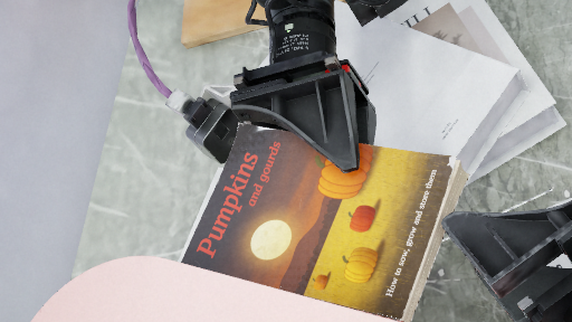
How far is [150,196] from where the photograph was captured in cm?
129.7

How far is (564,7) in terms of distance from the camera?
118.1 cm

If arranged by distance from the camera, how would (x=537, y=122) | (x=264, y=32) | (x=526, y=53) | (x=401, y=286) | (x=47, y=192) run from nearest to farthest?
(x=401, y=286) → (x=537, y=122) → (x=526, y=53) → (x=47, y=192) → (x=264, y=32)

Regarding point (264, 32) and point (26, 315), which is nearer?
point (26, 315)

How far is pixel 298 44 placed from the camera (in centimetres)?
91.7

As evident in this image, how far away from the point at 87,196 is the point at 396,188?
0.596 m

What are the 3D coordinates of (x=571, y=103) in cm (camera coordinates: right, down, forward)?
(28.7, -5.8, 112.0)

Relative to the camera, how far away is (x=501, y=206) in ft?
3.598

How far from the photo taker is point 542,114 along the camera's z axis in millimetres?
1088

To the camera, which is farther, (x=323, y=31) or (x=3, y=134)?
(x=3, y=134)

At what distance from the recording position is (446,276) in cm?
108.5

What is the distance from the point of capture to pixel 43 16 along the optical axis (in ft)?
4.216

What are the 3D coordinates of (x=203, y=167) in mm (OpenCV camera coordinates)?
(-95, 7, 1285)

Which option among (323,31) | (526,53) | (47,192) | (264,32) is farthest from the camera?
(264,32)

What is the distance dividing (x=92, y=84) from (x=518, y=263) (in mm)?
777

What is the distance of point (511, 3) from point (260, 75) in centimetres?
41.9

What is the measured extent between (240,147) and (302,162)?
6.0cm

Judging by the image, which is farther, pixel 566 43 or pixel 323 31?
pixel 566 43

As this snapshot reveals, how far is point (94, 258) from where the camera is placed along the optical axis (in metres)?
1.287

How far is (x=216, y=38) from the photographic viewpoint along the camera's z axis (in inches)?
53.94

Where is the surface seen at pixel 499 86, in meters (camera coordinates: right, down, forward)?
(0.204, -0.071, 1.058)

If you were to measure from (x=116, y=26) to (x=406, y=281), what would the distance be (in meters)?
0.745

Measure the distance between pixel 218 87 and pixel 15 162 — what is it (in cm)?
36.9
